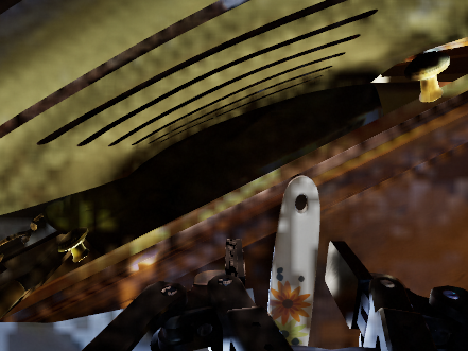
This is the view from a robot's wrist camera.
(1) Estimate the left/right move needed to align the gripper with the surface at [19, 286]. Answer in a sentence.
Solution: Relative to the jaws, the side-to-side position of the surface at [19, 286] is 24.4 cm to the left.
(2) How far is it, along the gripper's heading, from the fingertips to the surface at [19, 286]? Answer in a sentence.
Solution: The approach-axis offset between the TCP and the surface at [19, 286] is 18.6 cm.
